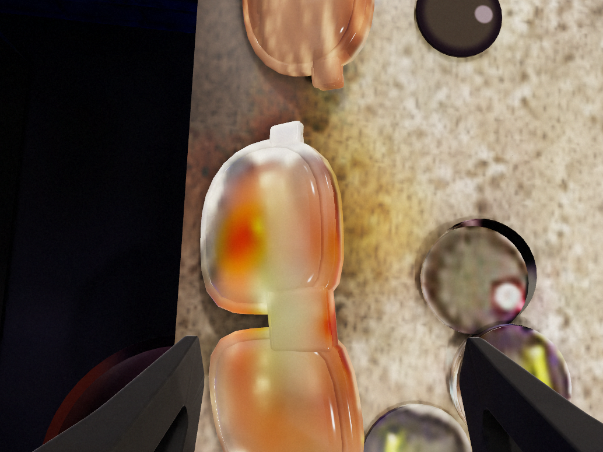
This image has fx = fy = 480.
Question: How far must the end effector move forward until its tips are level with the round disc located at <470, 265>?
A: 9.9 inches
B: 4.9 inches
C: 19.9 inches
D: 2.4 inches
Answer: D

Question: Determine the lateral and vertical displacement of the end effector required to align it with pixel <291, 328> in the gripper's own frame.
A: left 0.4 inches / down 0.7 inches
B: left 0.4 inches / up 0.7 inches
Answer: A

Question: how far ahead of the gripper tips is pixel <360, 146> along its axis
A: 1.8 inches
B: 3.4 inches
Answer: B

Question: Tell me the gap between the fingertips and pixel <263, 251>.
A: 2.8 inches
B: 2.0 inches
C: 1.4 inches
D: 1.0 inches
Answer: B

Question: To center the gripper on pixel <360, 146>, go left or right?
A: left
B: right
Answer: B

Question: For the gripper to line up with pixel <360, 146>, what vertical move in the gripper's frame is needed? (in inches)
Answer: Up 0.7 inches.

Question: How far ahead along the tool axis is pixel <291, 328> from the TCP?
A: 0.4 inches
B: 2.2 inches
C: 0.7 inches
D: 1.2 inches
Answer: D

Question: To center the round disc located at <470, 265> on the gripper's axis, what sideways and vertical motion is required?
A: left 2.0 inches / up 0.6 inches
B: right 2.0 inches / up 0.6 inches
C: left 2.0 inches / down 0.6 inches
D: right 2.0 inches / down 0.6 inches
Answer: D

